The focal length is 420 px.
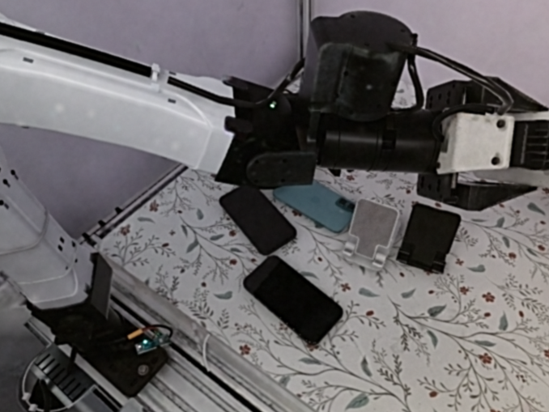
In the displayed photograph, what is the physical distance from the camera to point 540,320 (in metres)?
0.567

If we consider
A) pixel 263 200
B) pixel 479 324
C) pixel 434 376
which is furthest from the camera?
pixel 263 200

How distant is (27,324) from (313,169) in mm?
524

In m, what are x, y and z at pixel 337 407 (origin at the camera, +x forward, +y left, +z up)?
(0.518, -0.080, -0.255)

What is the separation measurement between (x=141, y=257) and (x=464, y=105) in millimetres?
544

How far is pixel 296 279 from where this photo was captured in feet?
2.060

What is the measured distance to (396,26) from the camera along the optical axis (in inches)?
11.90

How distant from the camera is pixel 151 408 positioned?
538 millimetres

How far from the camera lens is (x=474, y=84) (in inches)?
13.66

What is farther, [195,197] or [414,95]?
[414,95]

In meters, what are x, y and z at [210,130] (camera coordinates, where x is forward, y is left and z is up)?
(0.309, 0.044, 0.054)

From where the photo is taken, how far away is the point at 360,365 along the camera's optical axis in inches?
21.61

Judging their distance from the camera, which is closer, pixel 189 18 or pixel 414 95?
pixel 189 18

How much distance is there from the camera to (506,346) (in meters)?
0.549

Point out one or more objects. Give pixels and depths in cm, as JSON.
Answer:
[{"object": "small black phone stand", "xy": [428, 252], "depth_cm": 61.5}]

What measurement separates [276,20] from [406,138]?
2.351ft

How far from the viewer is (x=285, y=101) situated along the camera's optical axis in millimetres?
366

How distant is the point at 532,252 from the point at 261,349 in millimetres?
452
